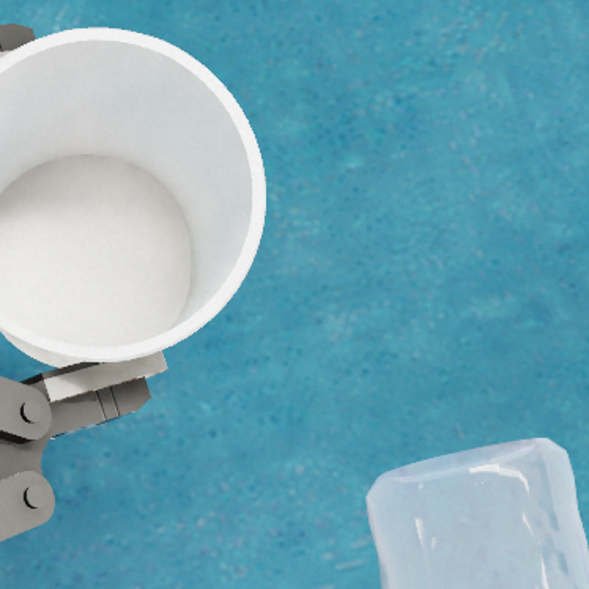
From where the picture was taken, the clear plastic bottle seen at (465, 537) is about 0.898 m away.
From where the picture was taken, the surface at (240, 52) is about 0.973 m away.
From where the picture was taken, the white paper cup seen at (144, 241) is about 0.847 m away.
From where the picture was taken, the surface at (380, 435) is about 0.958 m away.
